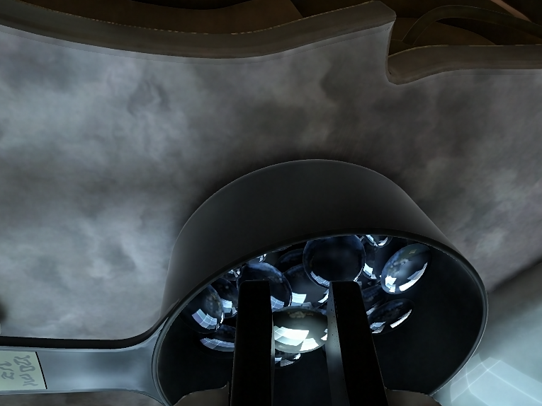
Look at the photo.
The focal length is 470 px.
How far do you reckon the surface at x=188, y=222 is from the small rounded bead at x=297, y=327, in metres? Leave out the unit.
0.04
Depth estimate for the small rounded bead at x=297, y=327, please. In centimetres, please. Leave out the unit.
11
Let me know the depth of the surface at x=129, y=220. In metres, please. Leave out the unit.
0.13
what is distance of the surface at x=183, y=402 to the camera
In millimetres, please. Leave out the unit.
86
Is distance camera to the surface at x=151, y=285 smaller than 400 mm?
Yes.
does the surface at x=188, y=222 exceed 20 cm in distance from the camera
No.
